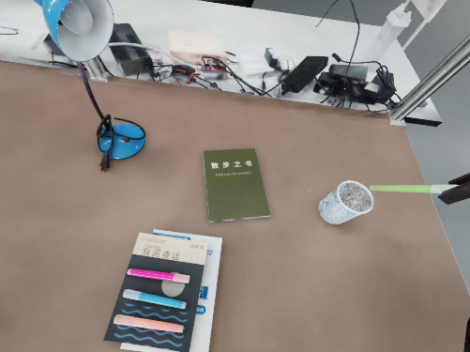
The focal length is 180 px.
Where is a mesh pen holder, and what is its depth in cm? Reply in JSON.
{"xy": [325, 216], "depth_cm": 51.1}
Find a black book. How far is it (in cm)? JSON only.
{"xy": [174, 261], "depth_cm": 40.9}
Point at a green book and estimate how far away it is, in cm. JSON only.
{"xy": [234, 188], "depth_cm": 53.8}
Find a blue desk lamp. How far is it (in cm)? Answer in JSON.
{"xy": [88, 20], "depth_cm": 30.4}
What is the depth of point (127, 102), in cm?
66.8
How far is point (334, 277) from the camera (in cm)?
46.2
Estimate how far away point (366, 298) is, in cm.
44.6
